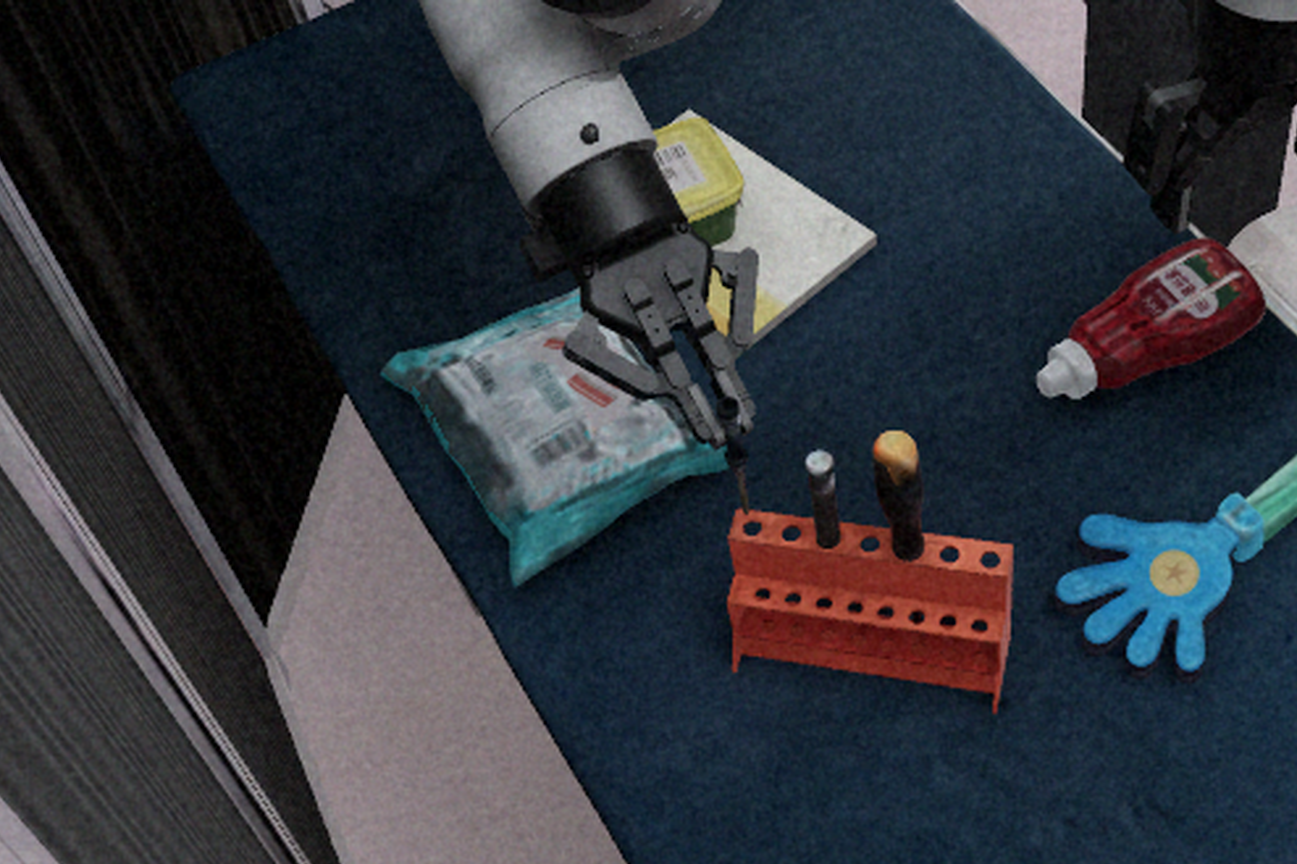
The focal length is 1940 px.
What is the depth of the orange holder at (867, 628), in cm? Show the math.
Physical span ≈ 17.8 cm
Edges: (730, 592), (1010, 629)
Span in the image = √((1010 − 730)² + (629 − 592)²) = 282 px
Depth = focal length × physical span ÷ span in the image = 1940 × 17.8 ÷ 282 = 122.5 cm
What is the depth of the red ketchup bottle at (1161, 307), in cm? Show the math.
Physical span ≈ 8.1 cm
Edges: (1139, 268), (1193, 362)
Span in the image = √((1193 − 1139)² + (362 − 268)²) = 108 px
Depth = focal length × physical span ÷ span in the image = 1940 × 8.1 ÷ 108 = 145.5 cm
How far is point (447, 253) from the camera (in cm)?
151.9
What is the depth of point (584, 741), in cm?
125.2
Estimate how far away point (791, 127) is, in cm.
157.4
